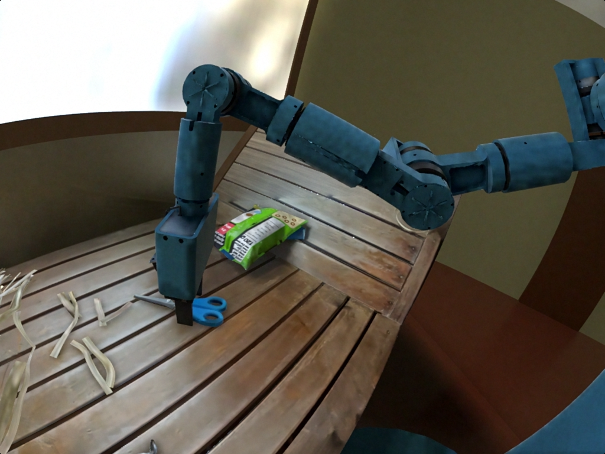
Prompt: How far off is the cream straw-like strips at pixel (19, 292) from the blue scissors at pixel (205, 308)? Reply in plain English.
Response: Roughly 28.6 cm in a straight line.

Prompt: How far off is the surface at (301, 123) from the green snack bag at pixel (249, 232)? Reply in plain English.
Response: Roughly 30.0 cm in a straight line.

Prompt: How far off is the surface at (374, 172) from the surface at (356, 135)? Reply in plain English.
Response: Roughly 5.0 cm in a straight line.

